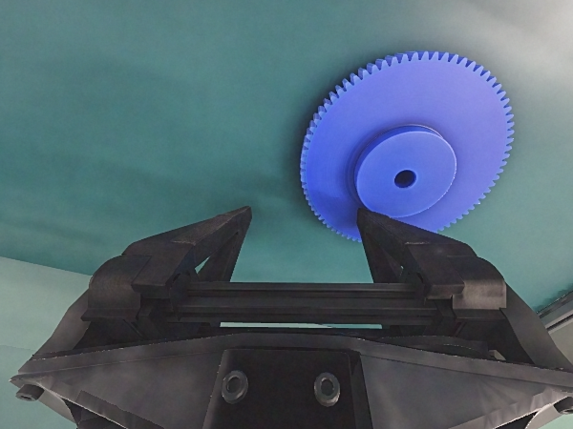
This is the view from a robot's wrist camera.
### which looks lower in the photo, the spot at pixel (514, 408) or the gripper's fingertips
the spot at pixel (514, 408)

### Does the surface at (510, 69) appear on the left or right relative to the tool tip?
right

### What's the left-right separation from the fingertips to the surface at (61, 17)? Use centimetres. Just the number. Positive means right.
-12.2

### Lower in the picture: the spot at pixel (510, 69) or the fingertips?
the fingertips

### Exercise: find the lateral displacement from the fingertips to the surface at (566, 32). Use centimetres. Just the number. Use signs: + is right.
12.9

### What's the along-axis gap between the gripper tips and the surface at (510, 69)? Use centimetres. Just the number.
1.4

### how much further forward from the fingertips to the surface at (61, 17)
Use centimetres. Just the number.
1.7

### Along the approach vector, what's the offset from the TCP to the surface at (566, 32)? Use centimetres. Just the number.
1.3

